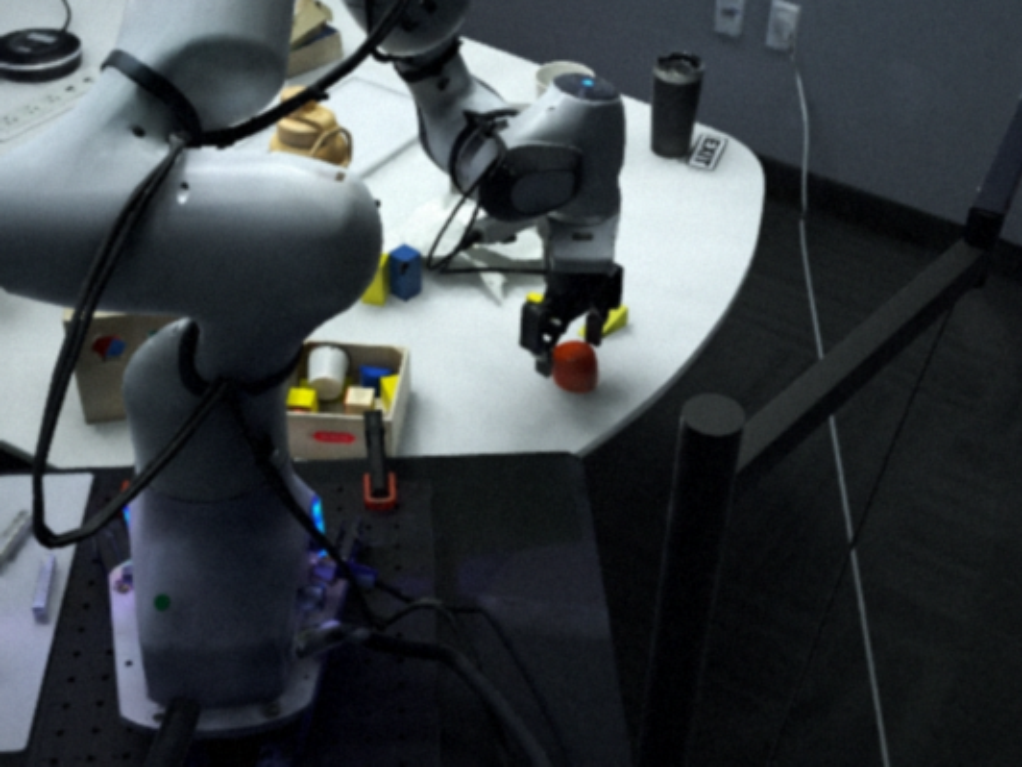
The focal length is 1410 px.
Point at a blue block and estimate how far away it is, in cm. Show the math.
Position in the image: (400, 285)
Endpoints: (404, 244), (407, 301)
Span in pixels = sqrt((407 - 404)**2 + (301 - 244)**2) = 57 px
Real span ~ 7.1 cm
Distance from the camera = focal length * real span / span in pixels = 1410 * 7.1 / 57 = 175.6 cm
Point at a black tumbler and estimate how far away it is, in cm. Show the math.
Position in the image: (675, 83)
Endpoints: (674, 159), (678, 50)
Span in pixels = sqrt((678 - 674)**2 + (159 - 50)**2) = 109 px
Real span ~ 15.6 cm
Distance from the camera = focal length * real span / span in pixels = 1410 * 15.6 / 109 = 201.8 cm
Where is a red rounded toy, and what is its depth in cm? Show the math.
Position in the image: (575, 375)
Endpoints: (575, 340), (575, 392)
Span in pixels = 392 - 340 = 52 px
Real span ~ 6.2 cm
Distance from the camera = focal length * real span / span in pixels = 1410 * 6.2 / 52 = 168.1 cm
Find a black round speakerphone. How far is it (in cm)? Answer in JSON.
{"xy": [54, 54], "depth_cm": 212.6}
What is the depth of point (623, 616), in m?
2.300
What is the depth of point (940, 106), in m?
2.969
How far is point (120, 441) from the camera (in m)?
1.532
